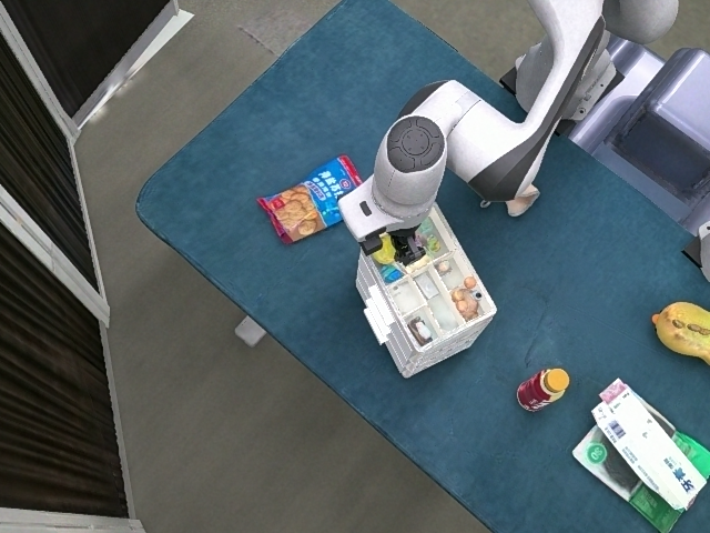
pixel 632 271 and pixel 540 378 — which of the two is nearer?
pixel 540 378

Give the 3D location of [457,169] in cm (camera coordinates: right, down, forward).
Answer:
(13.1, -12.4, 103.3)

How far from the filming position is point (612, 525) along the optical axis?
141.3cm

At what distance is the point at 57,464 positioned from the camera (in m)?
1.474

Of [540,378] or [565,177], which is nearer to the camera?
[540,378]

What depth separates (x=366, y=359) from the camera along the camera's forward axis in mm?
1483

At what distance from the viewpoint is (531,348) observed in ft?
4.942

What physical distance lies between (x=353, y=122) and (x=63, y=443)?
0.842 m

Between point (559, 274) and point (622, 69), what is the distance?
834 mm

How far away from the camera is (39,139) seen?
194.3cm

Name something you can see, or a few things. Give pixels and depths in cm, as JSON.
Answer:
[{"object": "white paper box", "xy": [669, 464], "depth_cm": 140.1}, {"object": "red bottle", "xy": [529, 392], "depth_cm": 139.2}, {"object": "yellow plush toy", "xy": [687, 335], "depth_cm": 144.3}]

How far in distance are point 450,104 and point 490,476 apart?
72.1cm

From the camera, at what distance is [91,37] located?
2.195 m

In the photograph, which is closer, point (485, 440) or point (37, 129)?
point (485, 440)

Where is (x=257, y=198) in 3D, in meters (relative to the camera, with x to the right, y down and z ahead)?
(-0.188, -0.132, 1.571)

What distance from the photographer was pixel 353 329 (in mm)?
1499

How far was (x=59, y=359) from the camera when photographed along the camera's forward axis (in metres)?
1.659

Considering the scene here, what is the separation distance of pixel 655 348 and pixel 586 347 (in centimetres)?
13.1
